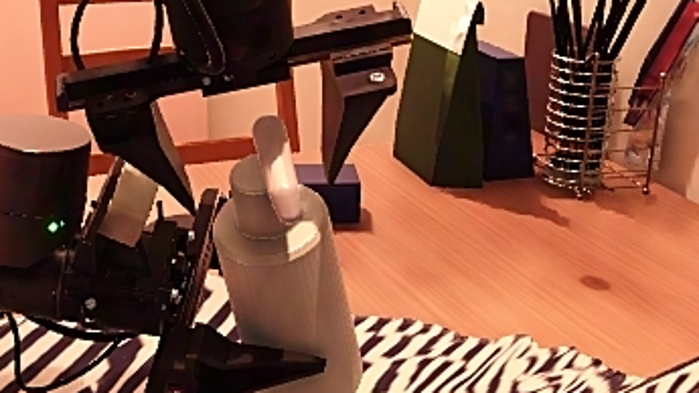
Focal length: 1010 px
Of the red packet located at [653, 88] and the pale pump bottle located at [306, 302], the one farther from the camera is the red packet.
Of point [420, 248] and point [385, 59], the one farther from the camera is point [420, 248].
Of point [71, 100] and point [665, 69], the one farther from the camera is point [665, 69].
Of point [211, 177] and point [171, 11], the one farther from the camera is point [211, 177].
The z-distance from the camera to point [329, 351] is 594 millimetres.
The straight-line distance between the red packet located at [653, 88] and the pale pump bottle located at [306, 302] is 668 millimetres.
